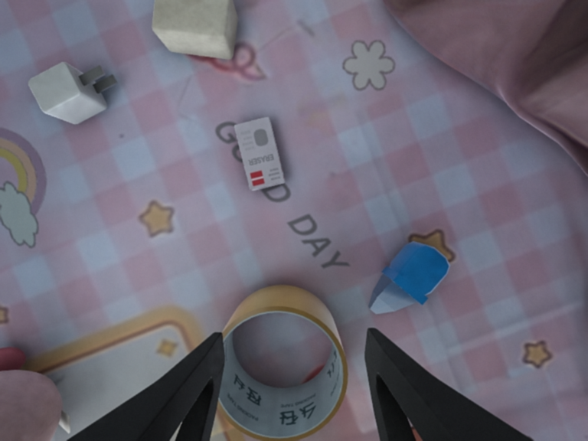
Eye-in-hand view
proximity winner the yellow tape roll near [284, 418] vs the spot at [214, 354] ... the spot at [214, 354]
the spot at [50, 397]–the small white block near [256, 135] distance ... 0.225m
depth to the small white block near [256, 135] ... 0.198m
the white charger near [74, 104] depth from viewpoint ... 0.189m
